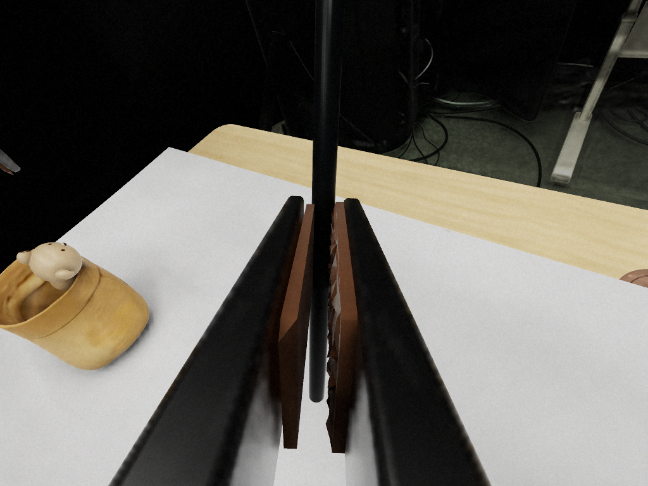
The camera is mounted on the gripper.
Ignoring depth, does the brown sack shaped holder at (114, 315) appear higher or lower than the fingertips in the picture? In the picture, the brown sack shaped holder at (114, 315) appears lower than the fingertips.
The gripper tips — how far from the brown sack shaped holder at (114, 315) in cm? 23.5 centimetres in a straight line.
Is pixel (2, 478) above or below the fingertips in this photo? In the photo, pixel (2, 478) is below the fingertips.
